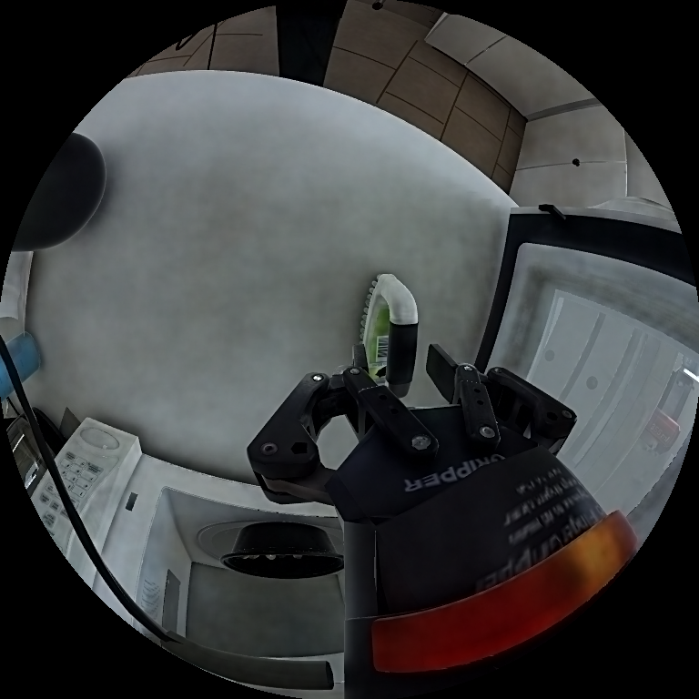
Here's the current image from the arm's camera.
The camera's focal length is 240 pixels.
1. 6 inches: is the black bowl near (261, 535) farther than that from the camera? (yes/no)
Yes
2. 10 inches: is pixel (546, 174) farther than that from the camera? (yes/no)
Yes
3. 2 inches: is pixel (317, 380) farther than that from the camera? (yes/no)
Yes
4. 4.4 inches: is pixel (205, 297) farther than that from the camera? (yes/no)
Yes
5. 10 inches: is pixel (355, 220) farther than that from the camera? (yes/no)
No
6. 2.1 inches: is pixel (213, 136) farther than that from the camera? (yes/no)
Yes
